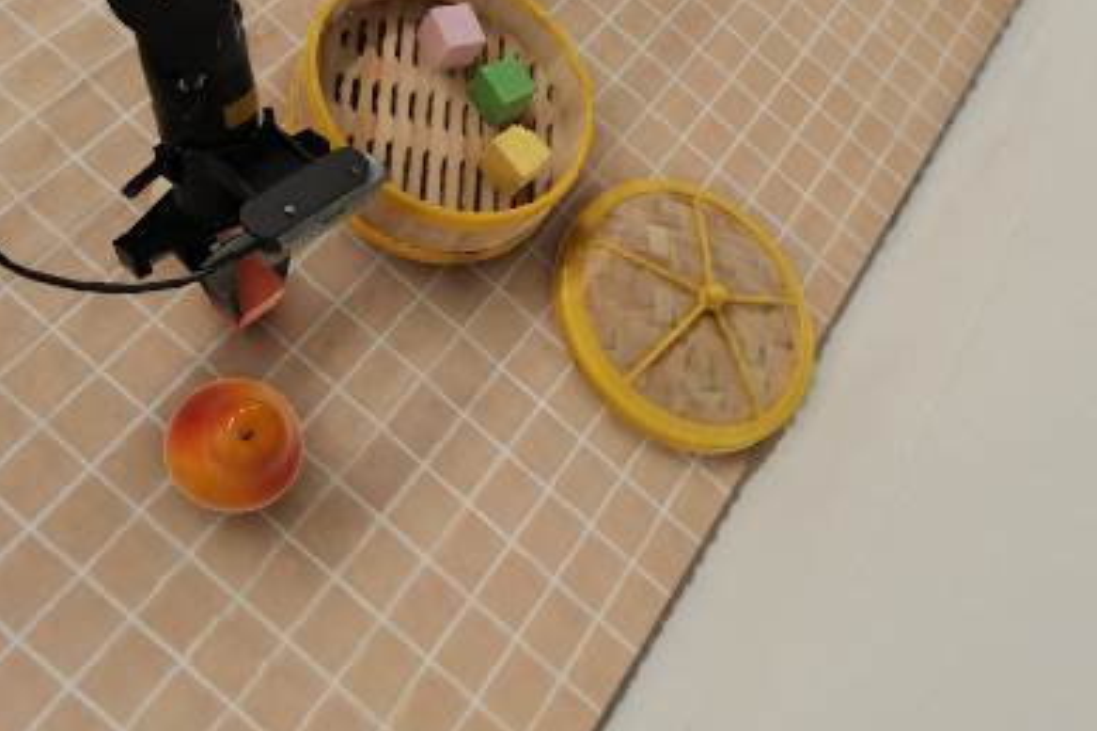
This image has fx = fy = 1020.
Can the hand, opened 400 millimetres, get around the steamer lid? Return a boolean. true
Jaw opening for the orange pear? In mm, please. 80 millimetres
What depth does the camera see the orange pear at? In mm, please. 566 millimetres
